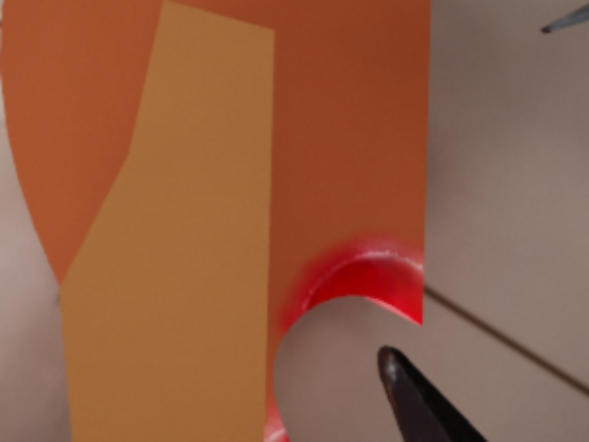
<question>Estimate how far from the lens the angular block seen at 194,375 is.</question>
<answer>The camera is 12.3 centimetres from the angular block seen at 194,375.</answer>
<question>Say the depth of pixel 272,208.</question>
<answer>I'd estimate 17.6 centimetres.</answer>
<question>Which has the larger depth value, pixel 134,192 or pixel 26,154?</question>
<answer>It would be pixel 26,154.</answer>
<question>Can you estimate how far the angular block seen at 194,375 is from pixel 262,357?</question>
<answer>My estimate is 2.1 centimetres.</answer>
